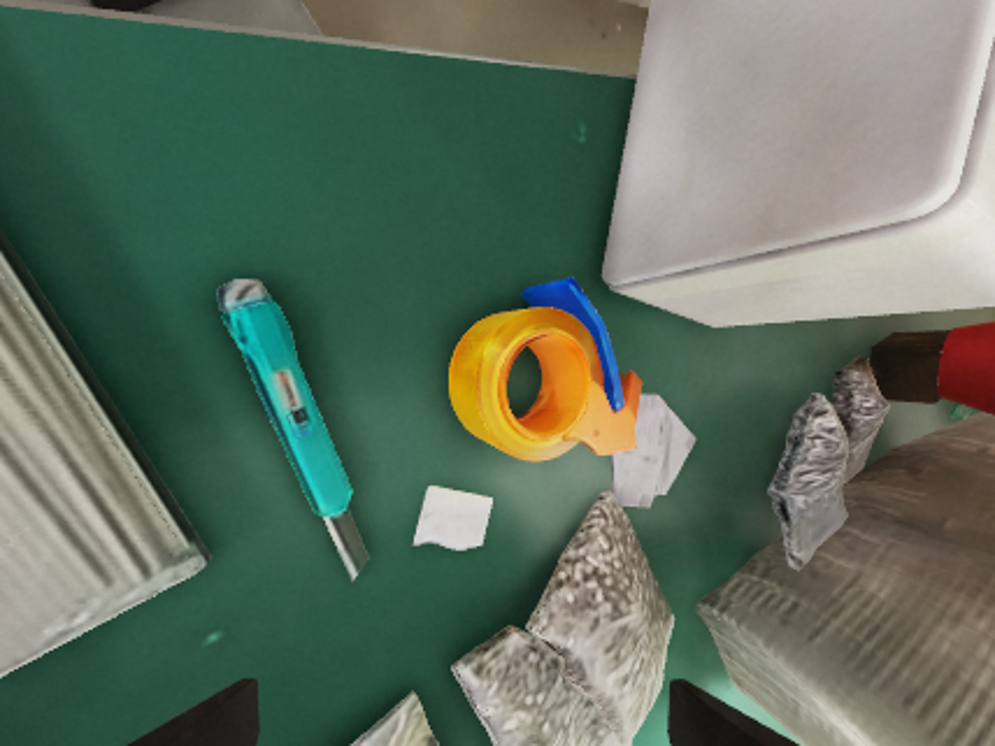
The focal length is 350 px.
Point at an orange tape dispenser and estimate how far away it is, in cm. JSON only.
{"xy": [582, 361], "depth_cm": 25.0}
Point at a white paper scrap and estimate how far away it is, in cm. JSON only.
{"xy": [438, 521], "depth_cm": 27.1}
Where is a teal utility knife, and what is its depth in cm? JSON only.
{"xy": [289, 407], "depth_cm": 20.6}
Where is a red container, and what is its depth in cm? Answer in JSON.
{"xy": [972, 363], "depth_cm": 48.9}
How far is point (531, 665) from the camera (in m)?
0.296
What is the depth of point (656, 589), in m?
0.363
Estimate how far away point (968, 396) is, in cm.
50.4
